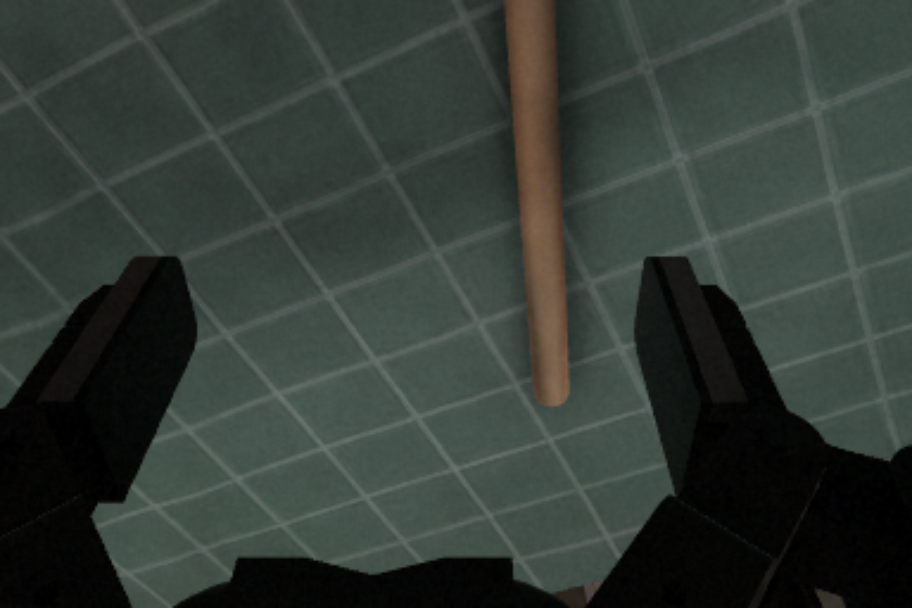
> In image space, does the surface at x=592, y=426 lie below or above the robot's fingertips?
Below
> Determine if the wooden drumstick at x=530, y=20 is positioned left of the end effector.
No
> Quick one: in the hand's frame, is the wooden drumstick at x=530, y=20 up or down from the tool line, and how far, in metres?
0.019 metres up
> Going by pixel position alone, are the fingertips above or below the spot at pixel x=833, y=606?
Above
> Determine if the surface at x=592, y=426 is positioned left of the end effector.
No
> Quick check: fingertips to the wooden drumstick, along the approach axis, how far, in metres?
Roughly 0.100 metres
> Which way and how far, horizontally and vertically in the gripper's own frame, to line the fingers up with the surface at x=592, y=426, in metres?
0.066 metres right, 0.177 metres down
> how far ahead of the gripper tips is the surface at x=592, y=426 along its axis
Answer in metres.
Roughly 0.118 metres
